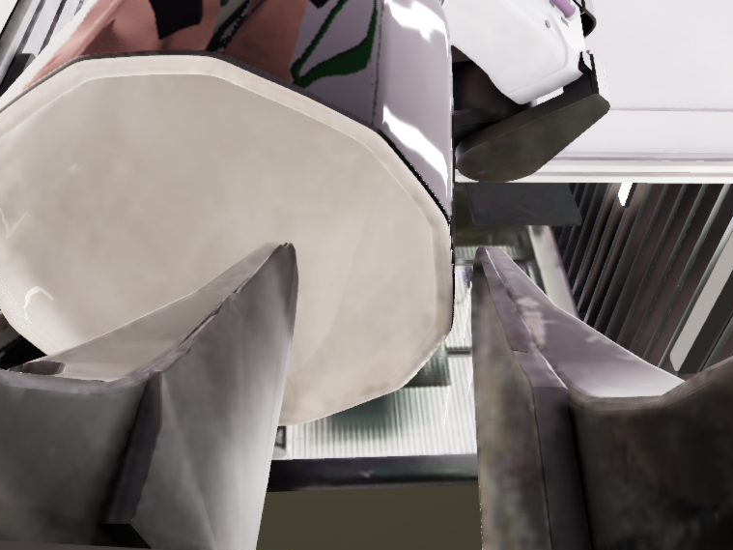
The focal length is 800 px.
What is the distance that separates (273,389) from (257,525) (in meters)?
0.022

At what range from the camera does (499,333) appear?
0.104 m

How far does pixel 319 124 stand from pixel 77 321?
0.094 m

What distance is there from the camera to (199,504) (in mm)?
96

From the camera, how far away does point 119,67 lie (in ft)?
0.359

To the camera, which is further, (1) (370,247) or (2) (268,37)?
(1) (370,247)

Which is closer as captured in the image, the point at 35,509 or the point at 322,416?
the point at 35,509

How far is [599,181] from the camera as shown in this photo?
3.435 ft

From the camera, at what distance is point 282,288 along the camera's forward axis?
142mm

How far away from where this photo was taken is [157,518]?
0.079 m

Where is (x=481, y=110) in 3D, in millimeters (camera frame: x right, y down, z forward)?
(78, -112, 540)

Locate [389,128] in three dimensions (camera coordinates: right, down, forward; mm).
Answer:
(3, -22, 117)

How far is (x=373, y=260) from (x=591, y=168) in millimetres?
908

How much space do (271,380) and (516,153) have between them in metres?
0.439

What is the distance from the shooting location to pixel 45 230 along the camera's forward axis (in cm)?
15.6

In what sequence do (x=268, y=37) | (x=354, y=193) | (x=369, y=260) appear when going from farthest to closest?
(x=354, y=193)
(x=369, y=260)
(x=268, y=37)

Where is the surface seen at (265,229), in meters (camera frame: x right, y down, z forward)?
(-0.025, -0.011, 0.201)

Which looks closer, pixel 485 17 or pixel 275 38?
pixel 275 38

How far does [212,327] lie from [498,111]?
46.4 centimetres

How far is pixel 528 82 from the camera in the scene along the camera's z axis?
0.495 meters

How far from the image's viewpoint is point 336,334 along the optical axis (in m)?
0.172

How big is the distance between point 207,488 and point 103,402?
0.034 meters

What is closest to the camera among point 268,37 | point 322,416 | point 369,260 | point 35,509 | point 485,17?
point 35,509
